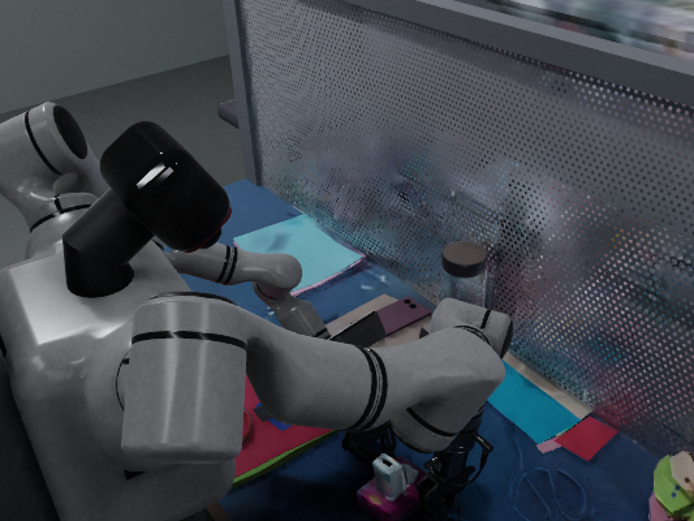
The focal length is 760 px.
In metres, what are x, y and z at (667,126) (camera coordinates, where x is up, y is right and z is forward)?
(0.167, 0.402, 0.958)

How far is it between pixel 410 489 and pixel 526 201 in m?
0.48

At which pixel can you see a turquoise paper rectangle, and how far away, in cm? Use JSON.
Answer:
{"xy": [512, 397], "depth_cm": 127.4}

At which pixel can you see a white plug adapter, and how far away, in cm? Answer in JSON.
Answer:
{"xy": [396, 483], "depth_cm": 105.3}

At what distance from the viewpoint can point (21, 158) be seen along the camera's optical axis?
0.82 meters

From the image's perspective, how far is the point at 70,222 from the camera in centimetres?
79.7

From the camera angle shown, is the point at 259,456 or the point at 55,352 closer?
the point at 55,352

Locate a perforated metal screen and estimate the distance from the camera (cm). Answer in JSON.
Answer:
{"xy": [318, 156], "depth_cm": 167.8}

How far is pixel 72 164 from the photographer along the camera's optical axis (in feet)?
2.77

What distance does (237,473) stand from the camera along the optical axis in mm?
1154

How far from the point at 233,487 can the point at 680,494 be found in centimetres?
62.8

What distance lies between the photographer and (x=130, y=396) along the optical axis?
497 millimetres

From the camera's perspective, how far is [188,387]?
486 mm

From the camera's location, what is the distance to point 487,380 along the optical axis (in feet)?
2.10

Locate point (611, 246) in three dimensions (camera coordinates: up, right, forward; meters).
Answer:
(0.020, 0.380, 1.095)

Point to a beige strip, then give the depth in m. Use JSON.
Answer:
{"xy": [508, 358], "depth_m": 1.354}

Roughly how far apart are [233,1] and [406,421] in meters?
1.31

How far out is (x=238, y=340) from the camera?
519mm

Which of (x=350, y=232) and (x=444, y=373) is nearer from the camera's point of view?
(x=444, y=373)

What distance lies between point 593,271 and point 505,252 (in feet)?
0.58
